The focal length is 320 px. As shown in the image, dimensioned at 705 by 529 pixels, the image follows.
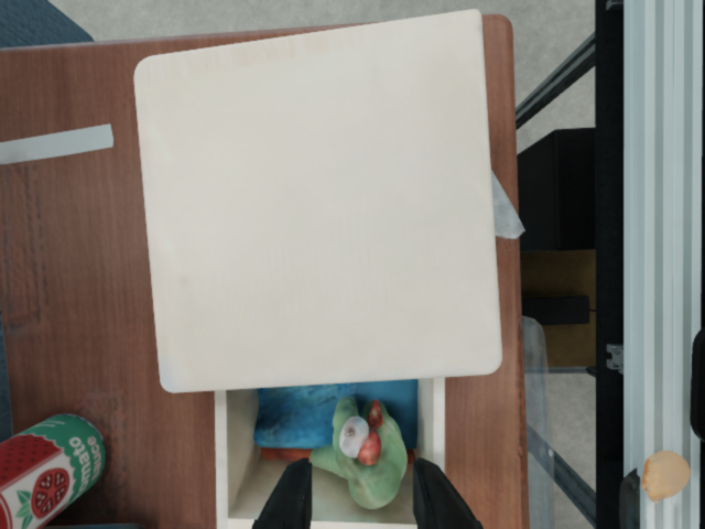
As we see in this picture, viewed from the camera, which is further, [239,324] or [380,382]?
[380,382]

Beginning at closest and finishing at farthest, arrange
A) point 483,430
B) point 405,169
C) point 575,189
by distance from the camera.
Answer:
1. point 405,169
2. point 483,430
3. point 575,189

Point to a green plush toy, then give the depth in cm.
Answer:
(376, 436), 15.7 cm

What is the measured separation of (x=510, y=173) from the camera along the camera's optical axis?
23.2 centimetres

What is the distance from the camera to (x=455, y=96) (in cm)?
13.3

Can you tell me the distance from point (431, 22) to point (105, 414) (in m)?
0.329

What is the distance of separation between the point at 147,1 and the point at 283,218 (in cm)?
117.9

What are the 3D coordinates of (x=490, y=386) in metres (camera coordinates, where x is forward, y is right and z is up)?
(0.236, 0.101, -0.089)

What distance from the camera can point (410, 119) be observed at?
13.4 centimetres

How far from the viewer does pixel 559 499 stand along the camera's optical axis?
896 mm

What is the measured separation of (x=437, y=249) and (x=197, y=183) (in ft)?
0.347

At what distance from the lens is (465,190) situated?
134 mm

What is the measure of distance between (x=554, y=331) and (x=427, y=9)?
890 mm

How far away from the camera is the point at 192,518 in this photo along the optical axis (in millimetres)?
247

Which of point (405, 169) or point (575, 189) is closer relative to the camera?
point (405, 169)

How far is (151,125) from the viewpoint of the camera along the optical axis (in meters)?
0.138

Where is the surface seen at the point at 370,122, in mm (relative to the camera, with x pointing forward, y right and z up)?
(135, 8, 59)

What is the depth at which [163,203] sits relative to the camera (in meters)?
0.139
